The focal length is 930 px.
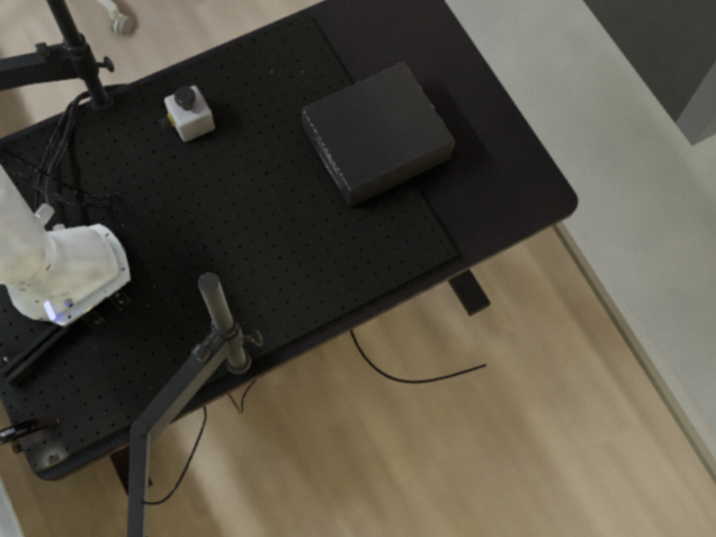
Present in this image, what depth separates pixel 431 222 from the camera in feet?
6.181

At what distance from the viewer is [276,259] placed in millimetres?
1848

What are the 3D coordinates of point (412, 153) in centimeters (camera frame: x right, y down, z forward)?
(10.9, -22.8, 185.0)

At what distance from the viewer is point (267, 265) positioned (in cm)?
185.2

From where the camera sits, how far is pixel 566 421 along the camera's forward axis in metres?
2.500

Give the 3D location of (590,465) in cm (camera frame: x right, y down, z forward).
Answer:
(62.2, 52.7, 245.7)

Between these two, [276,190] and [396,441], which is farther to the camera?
[396,441]

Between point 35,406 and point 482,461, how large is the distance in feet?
3.939

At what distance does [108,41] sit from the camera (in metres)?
2.923

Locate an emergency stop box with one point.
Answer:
[189, 123]

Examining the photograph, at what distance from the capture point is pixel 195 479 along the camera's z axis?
2430 millimetres

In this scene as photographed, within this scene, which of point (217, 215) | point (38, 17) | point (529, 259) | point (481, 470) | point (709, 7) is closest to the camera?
point (709, 7)

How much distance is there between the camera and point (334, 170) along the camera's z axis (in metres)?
1.856

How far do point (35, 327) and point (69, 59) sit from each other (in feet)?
1.675

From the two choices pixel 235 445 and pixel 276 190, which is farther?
pixel 235 445

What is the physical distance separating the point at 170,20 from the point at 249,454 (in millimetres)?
1393

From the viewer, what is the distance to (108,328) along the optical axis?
1791 millimetres

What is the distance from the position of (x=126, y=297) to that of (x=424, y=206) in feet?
2.018
